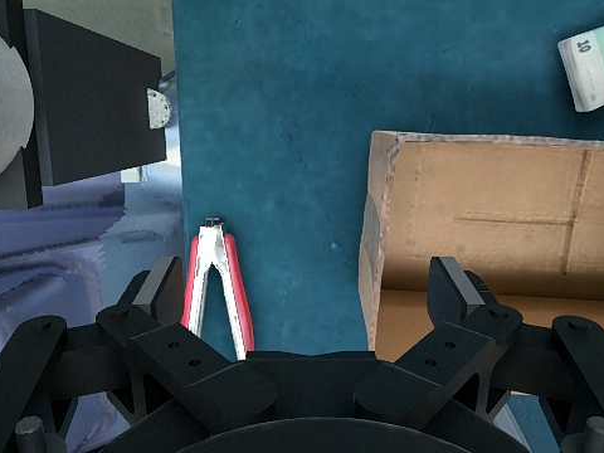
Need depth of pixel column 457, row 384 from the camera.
approximately 11.7 cm

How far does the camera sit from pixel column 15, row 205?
approximately 43.8 cm

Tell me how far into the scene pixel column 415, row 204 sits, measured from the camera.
approximately 43.9 cm

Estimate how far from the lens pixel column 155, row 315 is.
approximately 15.6 cm

